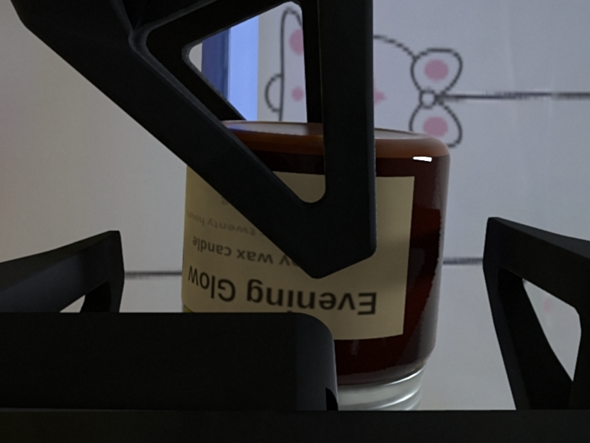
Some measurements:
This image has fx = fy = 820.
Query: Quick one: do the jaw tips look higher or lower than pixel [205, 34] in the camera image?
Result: Lower.
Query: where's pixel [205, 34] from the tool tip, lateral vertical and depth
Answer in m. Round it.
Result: 0.03 m left / 0.04 m up / 0.05 m forward.
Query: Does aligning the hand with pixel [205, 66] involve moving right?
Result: No.
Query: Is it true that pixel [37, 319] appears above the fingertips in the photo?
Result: No.
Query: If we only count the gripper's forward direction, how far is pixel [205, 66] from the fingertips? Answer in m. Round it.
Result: Roughly 0.17 m.
